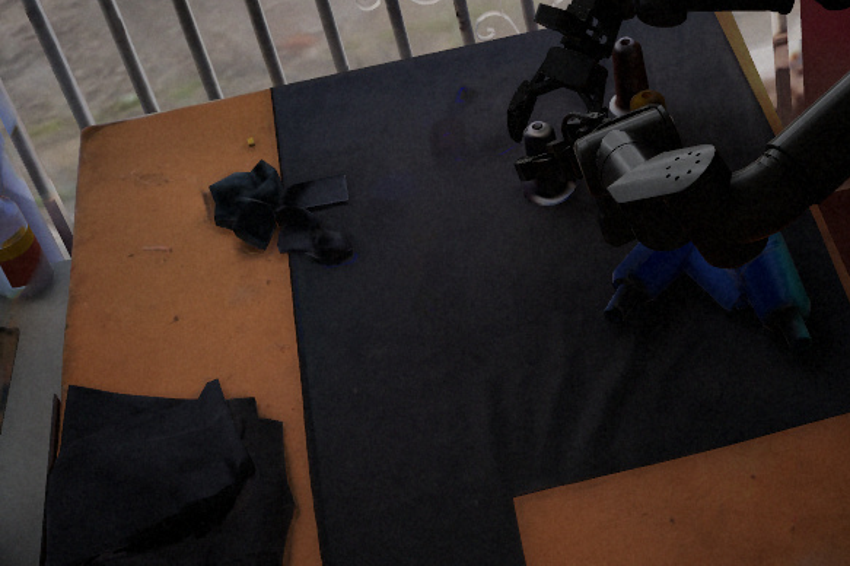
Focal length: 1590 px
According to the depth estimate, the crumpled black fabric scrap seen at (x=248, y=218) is 2.39 m from the camera.
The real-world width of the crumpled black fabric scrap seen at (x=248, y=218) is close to 0.11 m.
